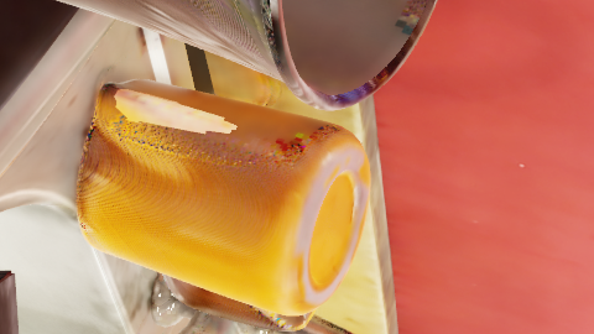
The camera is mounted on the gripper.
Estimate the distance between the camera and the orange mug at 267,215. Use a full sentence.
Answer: Seen from the camera, the orange mug at 267,215 lies at a depth of 47.5 cm.
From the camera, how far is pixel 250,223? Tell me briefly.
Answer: The distance from the camera to pixel 250,223 is 47.8 cm.
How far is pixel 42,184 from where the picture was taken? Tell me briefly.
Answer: Pixel 42,184 sits 49.4 cm from the camera.
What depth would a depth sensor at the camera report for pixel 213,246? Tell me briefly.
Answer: The distance from the camera to pixel 213,246 is 48.8 cm.
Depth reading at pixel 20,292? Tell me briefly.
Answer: Pixel 20,292 lies at roughly 60.3 cm from the camera.
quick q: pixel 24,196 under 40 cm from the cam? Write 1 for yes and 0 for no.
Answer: 0
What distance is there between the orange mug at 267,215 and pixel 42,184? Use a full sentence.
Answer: Taking depth into account, the orange mug at 267,215 and pixel 42,184 are 9.3 cm apart.
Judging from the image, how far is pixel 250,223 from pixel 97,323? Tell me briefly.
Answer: Straight-line distance, pixel 250,223 to pixel 97,323: 15.1 cm.
